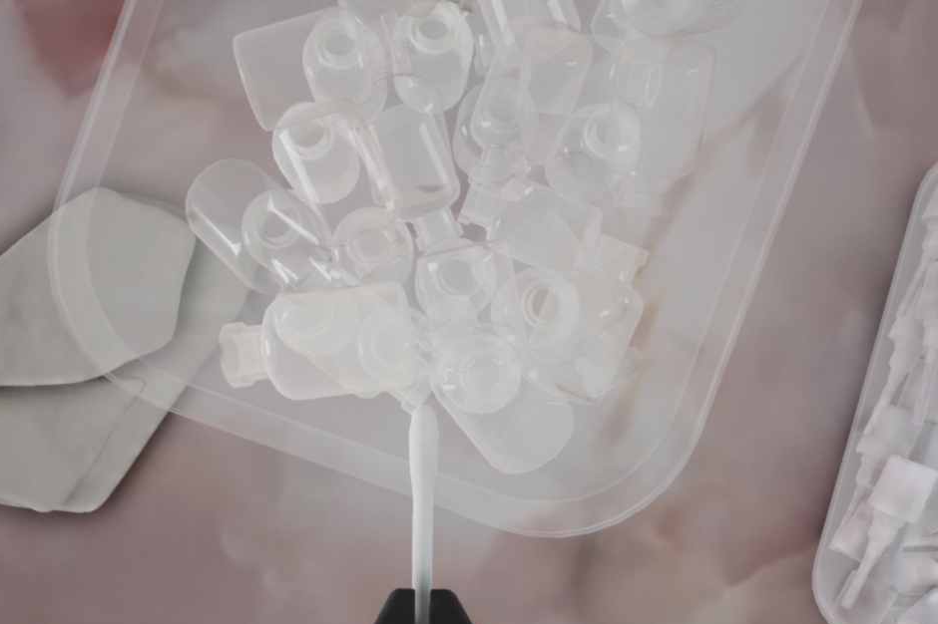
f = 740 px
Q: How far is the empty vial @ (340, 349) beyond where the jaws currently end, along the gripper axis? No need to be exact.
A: 4 cm
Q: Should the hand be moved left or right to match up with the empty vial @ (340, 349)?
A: left
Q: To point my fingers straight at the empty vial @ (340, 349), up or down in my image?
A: up
